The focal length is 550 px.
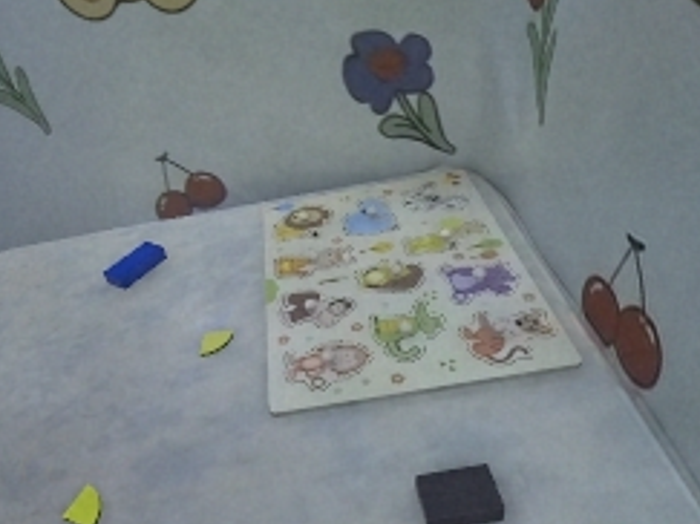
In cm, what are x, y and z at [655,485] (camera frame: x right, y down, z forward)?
(17.2, 13.0, 32.7)

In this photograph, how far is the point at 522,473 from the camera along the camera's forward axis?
13.37 inches

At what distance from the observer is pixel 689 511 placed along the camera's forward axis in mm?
314

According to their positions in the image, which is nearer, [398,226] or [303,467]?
[303,467]

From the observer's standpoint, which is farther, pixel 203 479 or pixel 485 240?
pixel 485 240

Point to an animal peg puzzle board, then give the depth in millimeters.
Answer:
[424, 378], 401 millimeters

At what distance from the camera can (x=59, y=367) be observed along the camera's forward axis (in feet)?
1.508

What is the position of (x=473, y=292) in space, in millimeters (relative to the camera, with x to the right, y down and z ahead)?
(99, 28, 473)

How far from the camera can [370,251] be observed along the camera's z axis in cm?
53.7

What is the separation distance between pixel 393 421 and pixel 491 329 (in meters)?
0.111

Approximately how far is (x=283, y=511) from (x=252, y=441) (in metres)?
0.060

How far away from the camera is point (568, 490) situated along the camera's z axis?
32.8 centimetres

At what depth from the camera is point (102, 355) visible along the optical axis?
0.466 metres

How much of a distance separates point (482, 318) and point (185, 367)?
24.3 centimetres

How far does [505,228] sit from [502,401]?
0.695 ft

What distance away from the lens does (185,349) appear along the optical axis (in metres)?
0.461

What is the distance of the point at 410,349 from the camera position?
0.426 m
